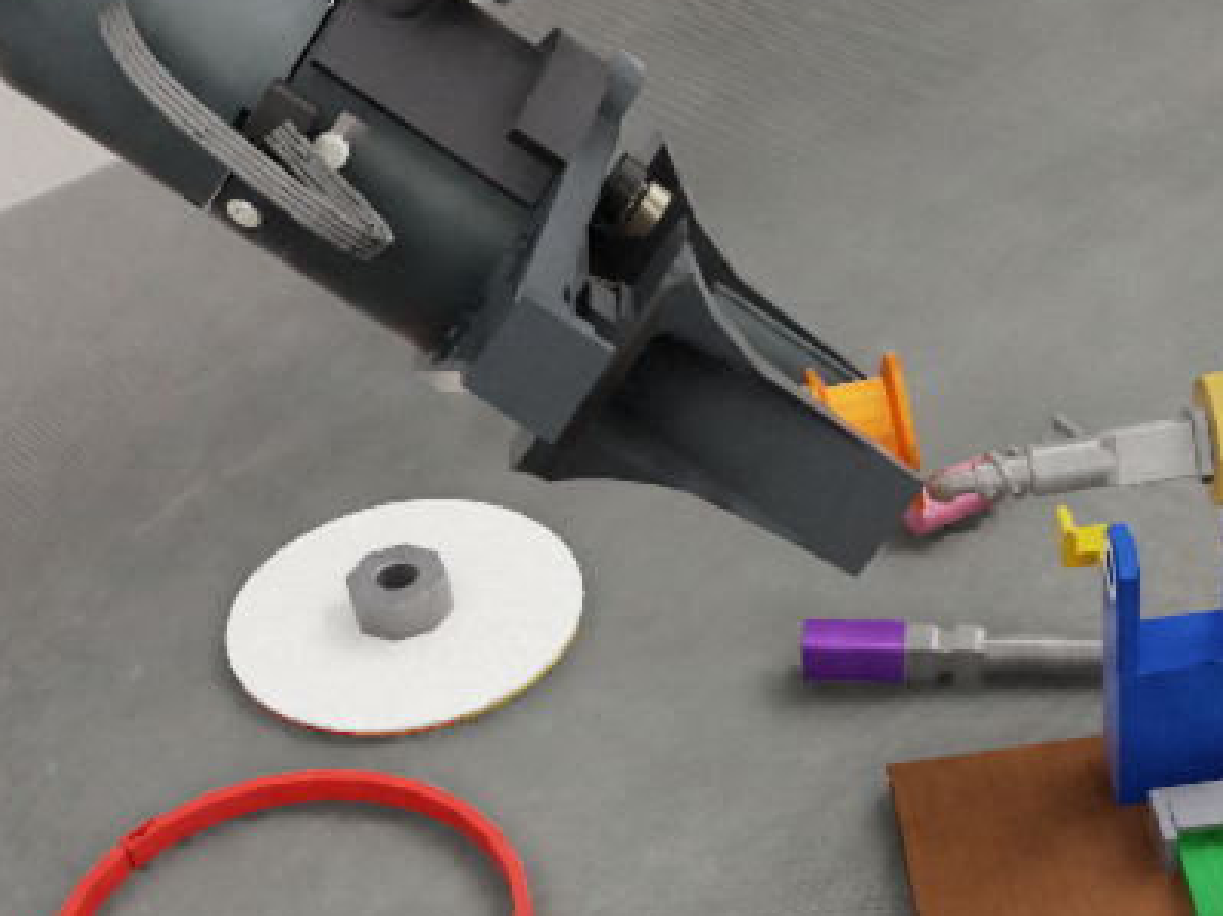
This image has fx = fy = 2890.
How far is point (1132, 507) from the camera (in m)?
0.838
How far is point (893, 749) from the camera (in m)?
0.774
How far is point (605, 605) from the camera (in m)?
0.832
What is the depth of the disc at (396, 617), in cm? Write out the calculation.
Physical span ≈ 10.4 cm
Edges: (230, 617), (581, 617)
Span in the image = 581 − 230 = 351 px
Depth = focal length × physical span ÷ span in the image = 2890 × 10.4 ÷ 351 = 85.6 cm
